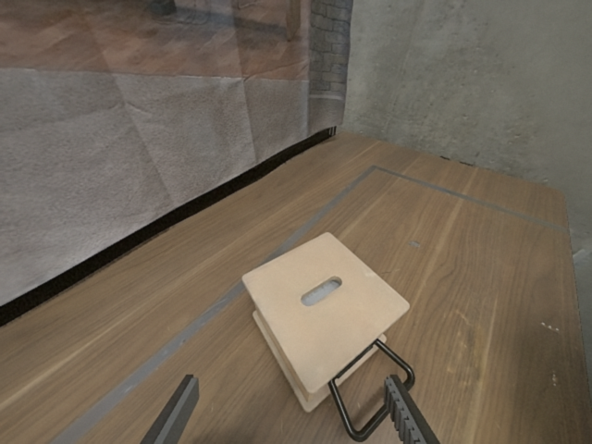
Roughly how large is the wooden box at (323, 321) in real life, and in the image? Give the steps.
Actual span ≈ 14.8 cm
Edges: (267, 262), (356, 356)
Span in the image = sqrt((356 - 267)^2 + (356 - 262)^2) = 129 px
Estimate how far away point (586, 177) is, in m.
0.599
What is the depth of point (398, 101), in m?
0.799
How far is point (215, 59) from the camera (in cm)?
40.6
